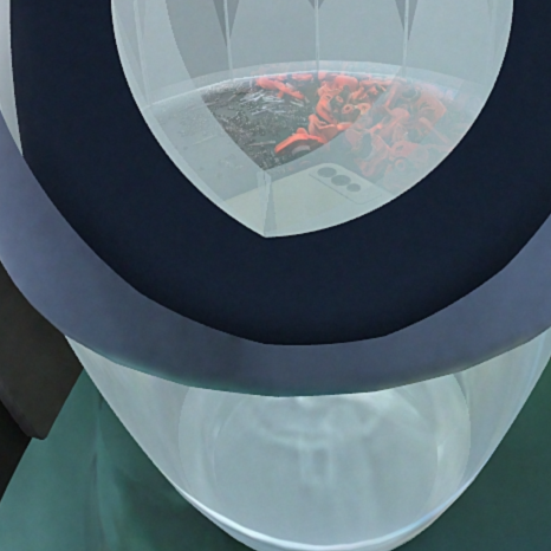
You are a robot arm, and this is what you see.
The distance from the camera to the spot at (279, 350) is 18 mm.
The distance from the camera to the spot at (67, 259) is 17 mm.
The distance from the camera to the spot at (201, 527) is 122 mm.
